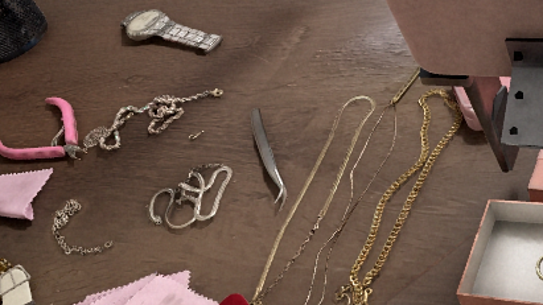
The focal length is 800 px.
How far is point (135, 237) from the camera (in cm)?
55.8
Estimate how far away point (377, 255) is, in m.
0.484
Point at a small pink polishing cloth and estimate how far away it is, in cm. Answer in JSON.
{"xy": [15, 192], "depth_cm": 62.5}
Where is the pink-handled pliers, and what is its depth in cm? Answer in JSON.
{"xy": [12, 153], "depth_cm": 65.5}
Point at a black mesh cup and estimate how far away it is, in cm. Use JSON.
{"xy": [23, 33], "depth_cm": 76.6}
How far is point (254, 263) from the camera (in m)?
0.509
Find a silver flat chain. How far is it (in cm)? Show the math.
Pixel: (179, 201)
Edge pixels: (157, 224), (232, 170)
Span in the image = √((232 - 157)² + (224 - 170)²) = 92 px
True span ≈ 6.5 cm
Distance from the camera = focal length · true span / span in the image = 800 · 6.5 / 92 = 56.5 cm
